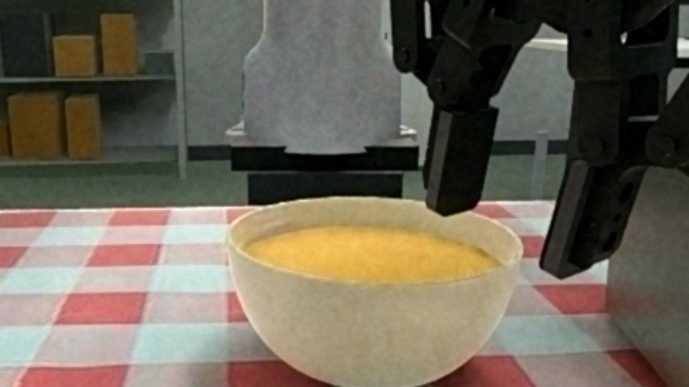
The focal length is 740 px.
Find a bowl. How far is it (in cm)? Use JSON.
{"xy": [431, 313], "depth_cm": 24.3}
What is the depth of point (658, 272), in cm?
29.3
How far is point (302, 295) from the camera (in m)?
0.25
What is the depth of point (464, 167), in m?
0.25
